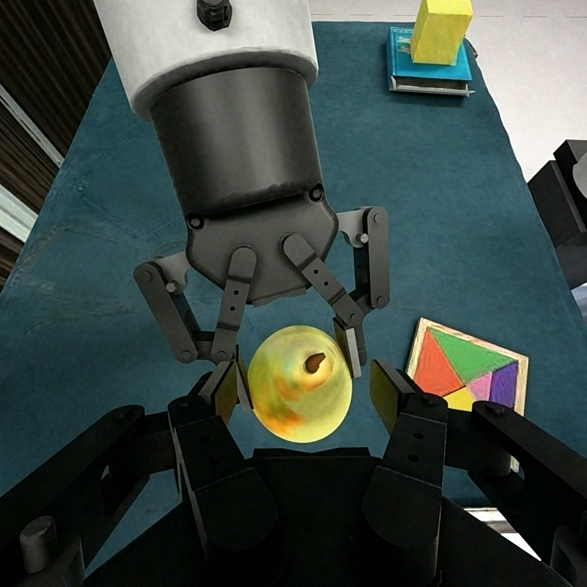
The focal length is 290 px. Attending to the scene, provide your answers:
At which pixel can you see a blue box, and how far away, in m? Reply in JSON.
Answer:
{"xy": [408, 79], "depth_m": 0.538}

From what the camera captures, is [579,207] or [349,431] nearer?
[349,431]

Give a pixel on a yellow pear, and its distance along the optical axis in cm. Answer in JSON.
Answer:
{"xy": [306, 384], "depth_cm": 12.6}

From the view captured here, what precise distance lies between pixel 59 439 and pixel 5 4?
1.092 metres

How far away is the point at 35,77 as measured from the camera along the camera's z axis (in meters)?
0.862

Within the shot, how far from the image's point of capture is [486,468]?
90 mm

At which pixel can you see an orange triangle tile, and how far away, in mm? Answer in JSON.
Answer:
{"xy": [442, 373], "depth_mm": 310}

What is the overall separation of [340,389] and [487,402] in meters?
0.076

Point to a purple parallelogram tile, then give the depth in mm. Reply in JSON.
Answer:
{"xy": [503, 390], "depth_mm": 303}

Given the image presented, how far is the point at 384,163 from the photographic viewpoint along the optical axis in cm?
45.1

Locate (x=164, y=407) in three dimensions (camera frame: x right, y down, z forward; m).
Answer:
(-0.136, 0.121, 0.304)

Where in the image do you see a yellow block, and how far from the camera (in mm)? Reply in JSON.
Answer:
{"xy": [439, 29], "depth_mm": 470}

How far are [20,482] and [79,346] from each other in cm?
32.4

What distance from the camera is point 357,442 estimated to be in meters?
0.290

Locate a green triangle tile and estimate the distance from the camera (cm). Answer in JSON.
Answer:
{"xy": [462, 353], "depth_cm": 31.8}

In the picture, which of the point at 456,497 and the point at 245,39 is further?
the point at 456,497

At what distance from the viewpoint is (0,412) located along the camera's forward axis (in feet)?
0.990

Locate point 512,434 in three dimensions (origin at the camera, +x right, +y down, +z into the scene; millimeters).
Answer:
(61, 39, 79)

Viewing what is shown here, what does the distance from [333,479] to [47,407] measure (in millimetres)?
369

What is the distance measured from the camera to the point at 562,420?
0.299 metres

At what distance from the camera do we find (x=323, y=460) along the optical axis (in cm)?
7.2

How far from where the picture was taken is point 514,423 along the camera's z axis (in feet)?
0.277

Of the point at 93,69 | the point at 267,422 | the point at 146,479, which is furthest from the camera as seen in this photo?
the point at 93,69
